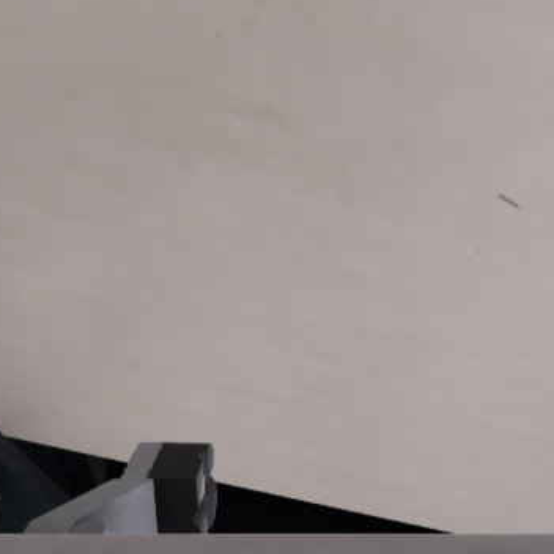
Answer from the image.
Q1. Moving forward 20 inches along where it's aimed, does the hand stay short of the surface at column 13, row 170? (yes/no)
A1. no

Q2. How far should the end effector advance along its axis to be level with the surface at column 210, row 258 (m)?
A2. about 0.308 metres

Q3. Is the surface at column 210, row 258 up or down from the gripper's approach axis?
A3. down

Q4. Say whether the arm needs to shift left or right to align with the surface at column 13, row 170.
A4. left

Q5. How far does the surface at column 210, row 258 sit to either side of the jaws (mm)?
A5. 100 millimetres left

